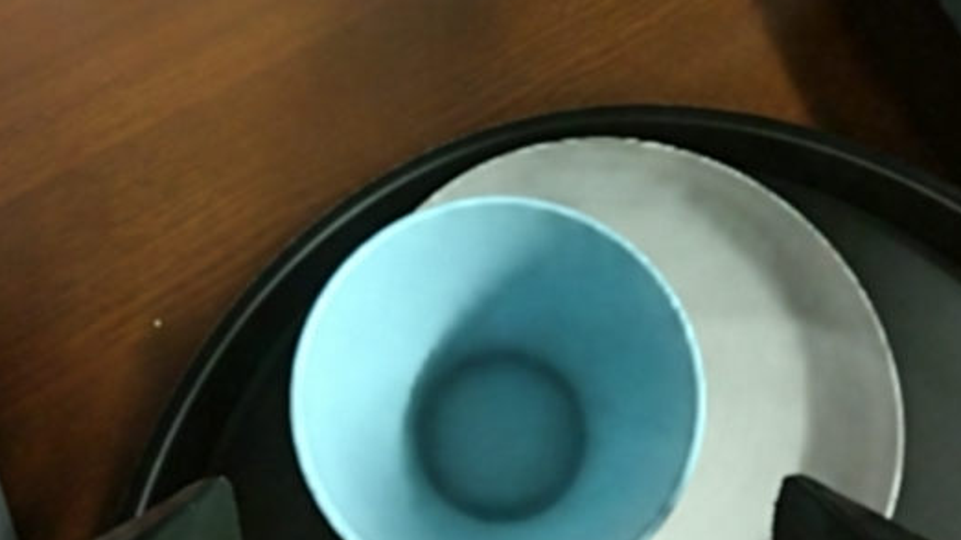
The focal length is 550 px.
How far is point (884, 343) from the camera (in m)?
0.183
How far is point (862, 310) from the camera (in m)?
0.190
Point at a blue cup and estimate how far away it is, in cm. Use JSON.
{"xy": [468, 461], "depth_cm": 17.4}
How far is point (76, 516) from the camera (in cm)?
20.0
